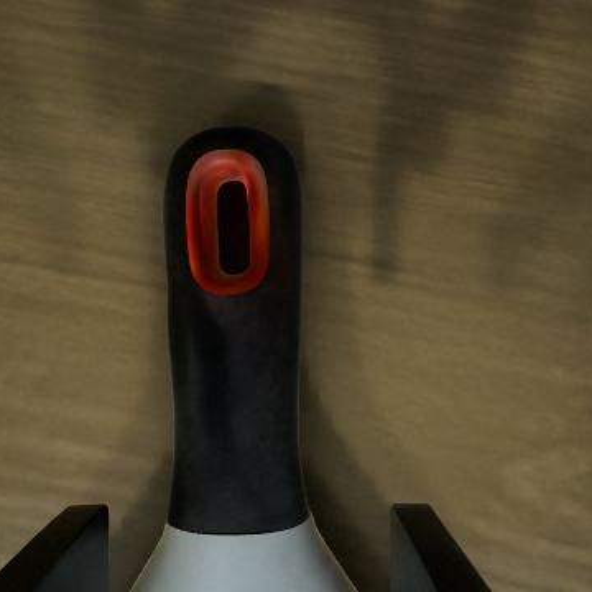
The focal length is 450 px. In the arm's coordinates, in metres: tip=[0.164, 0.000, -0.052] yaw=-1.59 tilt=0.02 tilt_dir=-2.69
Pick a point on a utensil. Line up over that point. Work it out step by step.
Utensil: pixel (216, 383)
Where the gripper would land: (254, 498)
Gap right in the image: about -0.010 m
Gap up in the image: about 0.027 m
Image right, in the arm's axes = (cos(yaw), sin(yaw)) = (cos(-1.59), sin(-1.59)) = (-0.019, -1.000)
Image up, in the arm's axes = (-sin(yaw), cos(yaw)) = (1.000, -0.019)
Move = gap right * image right + gap up * image up = -0.010 * (-0.019, -1.000) + 0.027 * (1.000, -0.019) = (0.027, 0.009) m
New position = tip + move = (0.164, 0.000) + (0.027, 0.009) = (0.191, 0.009) m
Distance to move = sqrt(0.027^2 + 0.009^2) = 0.028 m
Lined up before the move (within 0.02 m)? 0.028 >= 0.02, so no
